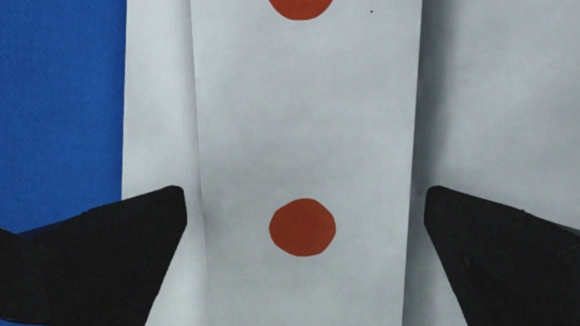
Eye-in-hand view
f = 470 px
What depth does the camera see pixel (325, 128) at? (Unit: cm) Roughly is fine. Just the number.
12
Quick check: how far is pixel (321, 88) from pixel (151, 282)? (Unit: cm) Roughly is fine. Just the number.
6
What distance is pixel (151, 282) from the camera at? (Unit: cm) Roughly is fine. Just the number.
11
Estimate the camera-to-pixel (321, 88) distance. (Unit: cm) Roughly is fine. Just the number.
11
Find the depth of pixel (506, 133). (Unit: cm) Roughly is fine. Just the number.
13
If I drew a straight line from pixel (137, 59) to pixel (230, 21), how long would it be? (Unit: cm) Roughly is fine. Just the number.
3
